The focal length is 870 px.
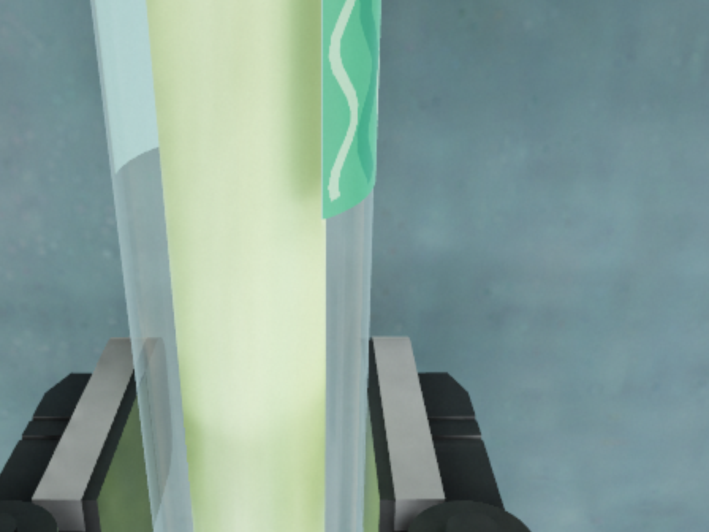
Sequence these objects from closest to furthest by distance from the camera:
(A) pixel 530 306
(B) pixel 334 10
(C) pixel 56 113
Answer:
(B) pixel 334 10 → (C) pixel 56 113 → (A) pixel 530 306

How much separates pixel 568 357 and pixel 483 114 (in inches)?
2.12

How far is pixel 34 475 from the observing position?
0.097 m

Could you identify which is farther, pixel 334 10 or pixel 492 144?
pixel 492 144

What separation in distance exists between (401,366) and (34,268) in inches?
3.29

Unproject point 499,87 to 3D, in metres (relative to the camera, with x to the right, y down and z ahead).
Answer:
(0.025, -0.031, 0.153)

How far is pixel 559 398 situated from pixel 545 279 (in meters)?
0.028

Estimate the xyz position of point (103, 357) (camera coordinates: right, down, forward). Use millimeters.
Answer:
(-33, 12, 113)

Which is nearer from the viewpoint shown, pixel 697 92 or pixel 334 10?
pixel 334 10

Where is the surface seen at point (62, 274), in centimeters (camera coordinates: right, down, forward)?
(-5.5, 0.2, 16.3)

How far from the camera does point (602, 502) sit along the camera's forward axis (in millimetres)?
193

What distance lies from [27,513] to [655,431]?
0.140 meters

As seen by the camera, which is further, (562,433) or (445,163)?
(562,433)

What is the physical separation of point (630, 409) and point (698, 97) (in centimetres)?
6.5

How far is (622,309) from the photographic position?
0.566 ft

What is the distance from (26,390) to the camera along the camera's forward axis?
0.173 m

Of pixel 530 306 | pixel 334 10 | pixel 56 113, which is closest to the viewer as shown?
pixel 334 10

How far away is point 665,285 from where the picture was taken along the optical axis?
171 millimetres

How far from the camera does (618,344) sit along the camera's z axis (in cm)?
17.6

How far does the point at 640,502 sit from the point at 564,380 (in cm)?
3.7

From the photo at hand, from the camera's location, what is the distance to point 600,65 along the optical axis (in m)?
0.152

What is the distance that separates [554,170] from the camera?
160mm

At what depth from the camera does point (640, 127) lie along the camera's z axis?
157mm
